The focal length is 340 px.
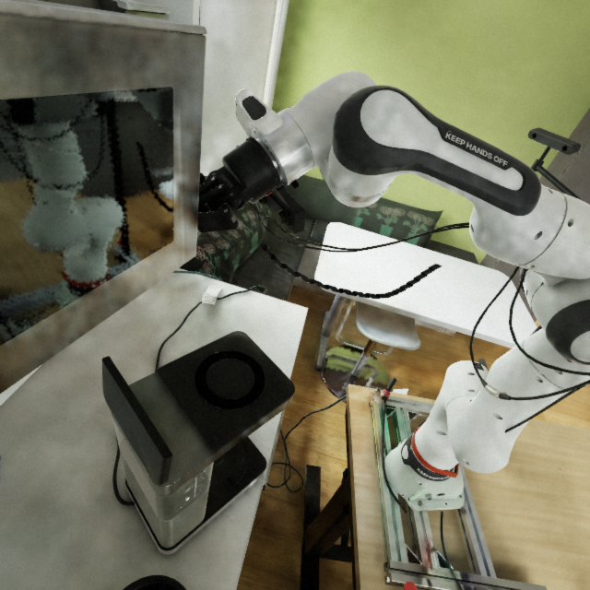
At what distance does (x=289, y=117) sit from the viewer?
44.6 cm

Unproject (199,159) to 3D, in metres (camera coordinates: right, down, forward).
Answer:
(-0.110, -0.156, 0.389)

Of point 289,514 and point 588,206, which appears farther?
point 289,514

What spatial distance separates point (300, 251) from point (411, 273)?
29.11 inches

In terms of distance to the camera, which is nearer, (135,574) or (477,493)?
(135,574)

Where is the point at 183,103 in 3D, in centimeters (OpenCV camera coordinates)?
(-10.8, -18.6, 32.9)

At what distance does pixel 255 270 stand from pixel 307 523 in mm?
1283

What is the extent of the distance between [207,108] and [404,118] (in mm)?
340

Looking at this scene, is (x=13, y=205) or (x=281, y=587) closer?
(x=13, y=205)

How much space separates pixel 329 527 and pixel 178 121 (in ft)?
4.117

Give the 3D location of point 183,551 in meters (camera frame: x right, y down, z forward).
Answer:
(-0.214, 0.494, 0.651)

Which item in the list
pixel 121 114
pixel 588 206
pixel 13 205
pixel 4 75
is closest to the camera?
pixel 4 75

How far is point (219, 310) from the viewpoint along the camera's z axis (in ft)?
3.793

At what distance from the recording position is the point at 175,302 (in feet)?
3.726

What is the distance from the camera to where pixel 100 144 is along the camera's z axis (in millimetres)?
263

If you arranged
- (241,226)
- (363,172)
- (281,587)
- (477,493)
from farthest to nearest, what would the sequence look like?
(241,226) → (281,587) → (477,493) → (363,172)

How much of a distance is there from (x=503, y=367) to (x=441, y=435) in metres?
0.248

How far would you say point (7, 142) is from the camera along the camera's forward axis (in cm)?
20.6

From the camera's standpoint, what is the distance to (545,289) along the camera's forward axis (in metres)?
0.519

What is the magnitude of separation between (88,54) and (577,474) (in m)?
1.570

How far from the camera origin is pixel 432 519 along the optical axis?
2.985ft

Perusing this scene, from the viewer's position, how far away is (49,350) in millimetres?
304

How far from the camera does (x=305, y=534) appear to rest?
141.7 cm
